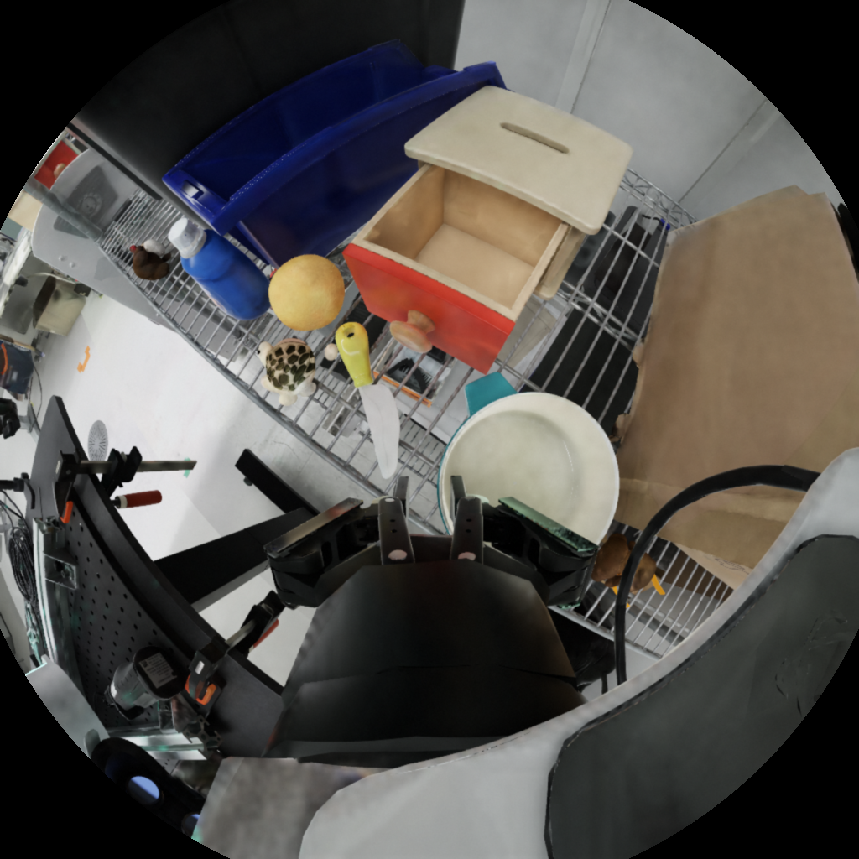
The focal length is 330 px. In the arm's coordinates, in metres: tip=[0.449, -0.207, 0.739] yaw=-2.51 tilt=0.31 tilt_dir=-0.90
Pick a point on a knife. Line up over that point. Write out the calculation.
Knife: at (375, 409)
Going straight down, the gripper lands at: (432, 467)
Gap right in the picture ~ -0.044 m
Gap up in the picture ~ 0.060 m
Picture right, in the arm's axes = (cos(yaw), sin(yaw)) = (cos(-2.51), sin(-2.51)) = (-0.807, -0.590)
Picture up, in the arm's axes = (-sin(yaw), cos(yaw)) = (0.590, -0.807)
Move = gap right * picture right + gap up * picture up = -0.044 * (-0.807, -0.590) + 0.060 * (0.590, -0.807) = (0.071, -0.022) m
Goal = tip + move = (0.449, -0.207) + (0.071, -0.022) = (0.520, -0.229) m
Length of the move = sqrt(0.071**2 + (-0.022)**2) = 0.074 m
Already lined up (within 0.02 m)? 0.074 >= 0.02, so no
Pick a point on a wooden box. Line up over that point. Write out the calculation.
Wooden box: at (472, 215)
Going straight down, the gripper lands at: (432, 467)
Gap right in the picture ~ 0.038 m
Gap up in the picture ~ 0.230 m
Picture right, in the arm's axes = (cos(yaw), sin(yaw)) = (cos(-2.51), sin(-2.51)) = (-0.807, -0.590)
Picture up, in the arm's axes = (-sin(yaw), cos(yaw)) = (0.590, -0.807)
Move = gap right * picture right + gap up * picture up = 0.038 * (-0.807, -0.590) + 0.230 * (0.590, -0.807) = (0.105, -0.208) m
Goal = tip + move = (0.449, -0.207) + (0.105, -0.208) = (0.554, -0.415) m
Length of the move = sqrt(0.105**2 + (-0.208)**2) = 0.233 m
Already lined up (within 0.02 m)? 0.233 >= 0.02, so no
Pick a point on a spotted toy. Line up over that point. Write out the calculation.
Spotted toy: at (281, 359)
Going straight down, the gripper lands at: (432, 467)
Gap right in the picture ~ -0.118 m
Gap up in the picture ~ 0.099 m
Picture right, in the arm's axes = (cos(yaw), sin(yaw)) = (cos(-2.51), sin(-2.51)) = (-0.807, -0.590)
Picture up, in the arm's axes = (-sin(yaw), cos(yaw)) = (0.590, -0.807)
Move = gap right * picture right + gap up * picture up = -0.118 * (-0.807, -0.590) + 0.099 * (0.590, -0.807) = (0.154, -0.010) m
Goal = tip + move = (0.449, -0.207) + (0.154, -0.010) = (0.603, -0.217) m
Length of the move = sqrt(0.154**2 + (-0.010)**2) = 0.154 m
Already lined up (within 0.02 m)? 0.154 >= 0.02, so no
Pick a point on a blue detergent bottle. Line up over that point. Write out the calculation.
Blue detergent bottle: at (236, 286)
Going straight down, the gripper lands at: (432, 467)
Gap right in the picture ~ -0.155 m
Gap up in the picture ~ 0.156 m
Picture right, in the arm's axes = (cos(yaw), sin(yaw)) = (cos(-2.51), sin(-2.51)) = (-0.807, -0.590)
Picture up, in the arm's axes = (-sin(yaw), cos(yaw)) = (0.590, -0.807)
Move = gap right * picture right + gap up * picture up = -0.155 * (-0.807, -0.590) + 0.156 * (0.590, -0.807) = (0.217, -0.034) m
Goal = tip + move = (0.449, -0.207) + (0.217, -0.034) = (0.666, -0.241) m
Length of the move = sqrt(0.217**2 + (-0.034)**2) = 0.220 m
Already lined up (within 0.02 m)? 0.220 >= 0.02, so no
